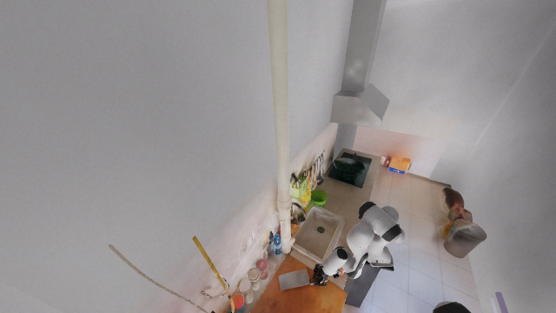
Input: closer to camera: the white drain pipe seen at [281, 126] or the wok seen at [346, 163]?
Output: white drain pipe
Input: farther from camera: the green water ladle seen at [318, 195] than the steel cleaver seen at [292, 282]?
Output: Yes.
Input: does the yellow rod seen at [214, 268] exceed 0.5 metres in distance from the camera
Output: Yes.
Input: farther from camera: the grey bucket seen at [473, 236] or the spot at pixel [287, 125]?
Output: grey bucket seen at [473, 236]
